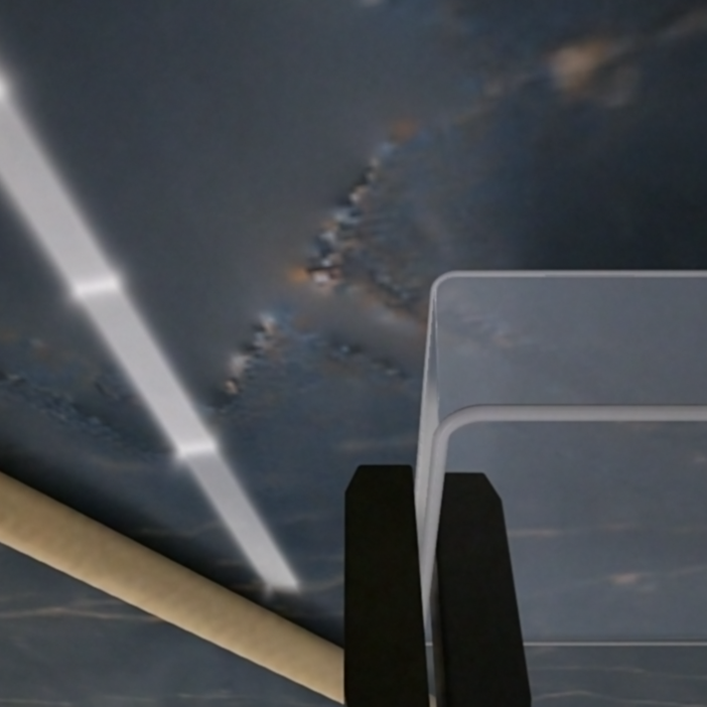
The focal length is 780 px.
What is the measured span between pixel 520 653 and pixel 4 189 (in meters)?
0.115

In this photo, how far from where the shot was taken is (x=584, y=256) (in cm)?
13.9

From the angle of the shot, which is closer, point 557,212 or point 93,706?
point 557,212

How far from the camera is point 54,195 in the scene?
5.52 inches

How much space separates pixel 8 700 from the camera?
314 millimetres

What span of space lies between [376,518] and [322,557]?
107 mm

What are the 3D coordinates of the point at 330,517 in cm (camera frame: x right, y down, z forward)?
(-0.6, 4.3, 20.4)

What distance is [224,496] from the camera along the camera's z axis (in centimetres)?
20.1

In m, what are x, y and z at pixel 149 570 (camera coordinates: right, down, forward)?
(-0.055, 0.059, 0.211)

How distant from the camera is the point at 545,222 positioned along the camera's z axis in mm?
135

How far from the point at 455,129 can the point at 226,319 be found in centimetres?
6.1

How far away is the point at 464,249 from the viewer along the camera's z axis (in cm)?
14.1

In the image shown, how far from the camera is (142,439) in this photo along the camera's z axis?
0.188 m

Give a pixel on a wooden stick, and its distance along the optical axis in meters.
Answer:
(107,564), 0.205 meters

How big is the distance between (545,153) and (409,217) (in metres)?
0.025

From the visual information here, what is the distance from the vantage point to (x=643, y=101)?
11.8 cm

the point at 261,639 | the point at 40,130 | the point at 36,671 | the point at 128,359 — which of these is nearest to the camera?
the point at 40,130

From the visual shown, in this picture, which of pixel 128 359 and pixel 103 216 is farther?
pixel 128 359
